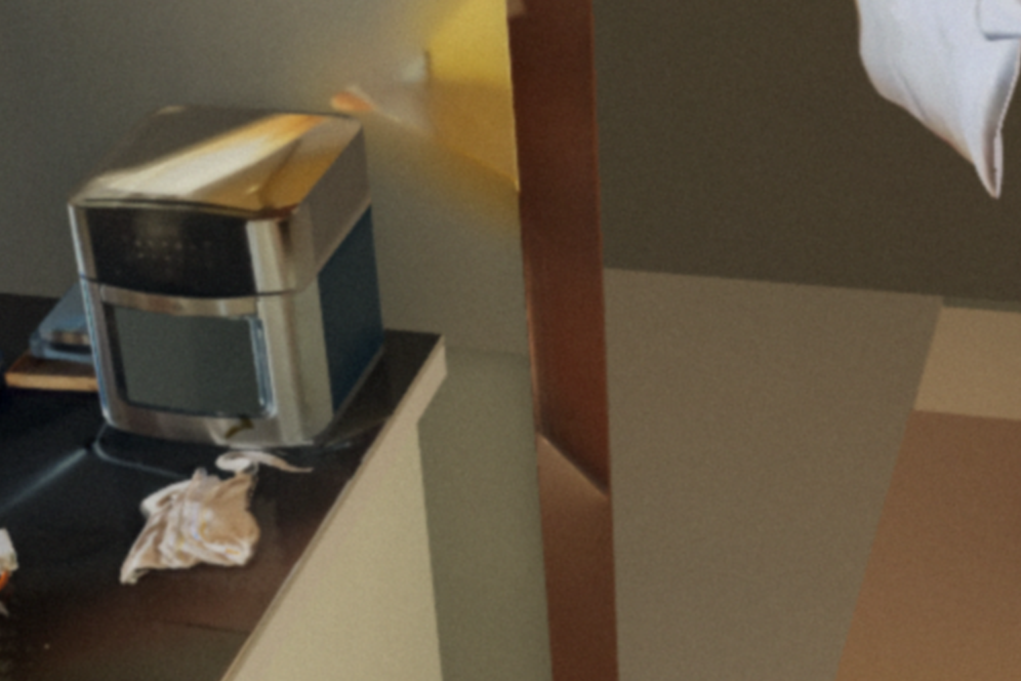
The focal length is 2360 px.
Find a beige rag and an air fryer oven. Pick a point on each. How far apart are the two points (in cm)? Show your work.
Beige rag: at (216, 526), depth ≈ 301.5 cm
Air fryer oven: at (275, 343), depth ≈ 308.7 cm
Gap in the image plane ≈ 24.2 cm
Depth gap = 308.7 − 301.5 = 7.2 cm
Distance = √(gap in the image plane² + depth gap²) = √(24.2² + 7.2²) = 25.2 cm
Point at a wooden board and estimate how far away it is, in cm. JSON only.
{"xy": [68, 380], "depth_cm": 337.8}
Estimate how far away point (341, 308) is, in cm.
320.3
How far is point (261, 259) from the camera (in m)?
3.029
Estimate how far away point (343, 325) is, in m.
3.216
